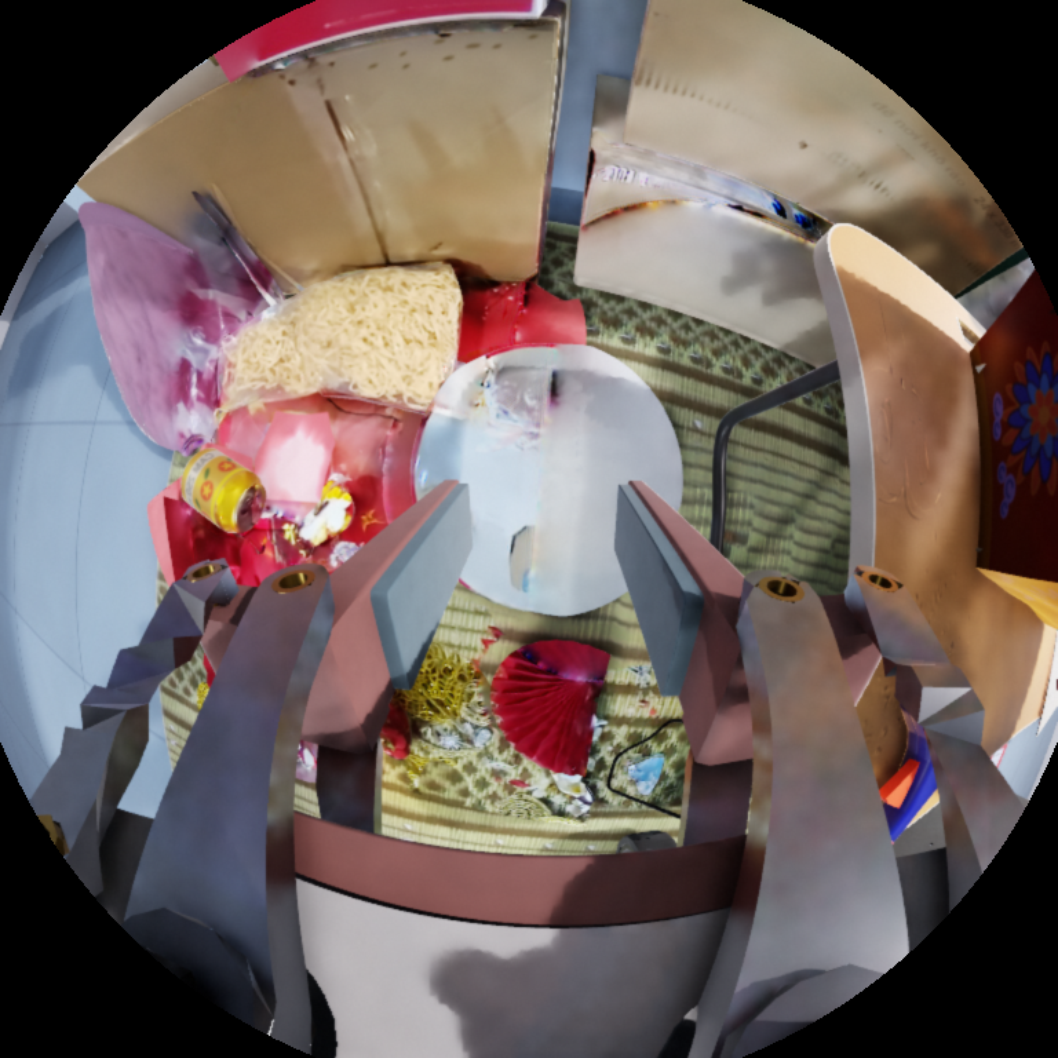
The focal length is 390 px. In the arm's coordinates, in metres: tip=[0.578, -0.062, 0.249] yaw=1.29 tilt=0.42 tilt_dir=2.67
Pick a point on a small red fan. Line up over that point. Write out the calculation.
Small red fan: pixel (532, 700)
Where the gripper would land: (524, 533)
Offset right in the image ≈ 0.010 m
Offset up in the image ≈ -0.167 m
Image right, in the arm's axes = (cos(yaw), sin(yaw)) = (cos(1.29), sin(1.29)) = (0.277, 0.961)
Image up, in the arm's axes = (-sin(yaw), cos(yaw)) = (-0.961, 0.277)
Move = offset right * image right + offset up * image up = 0.010 * (0.277, 0.961) + (-0.167) * (-0.961, 0.277) = (0.163, -0.037) m
Goal = tip + move = (0.578, -0.062) + (0.163, -0.037) = (0.741, -0.099) m
Distance to move = sqrt(0.163^2 + (-0.037)^2) = 0.167 m
Lined up before moving (within 0.02 m)? 0.167 >= 0.02, so no
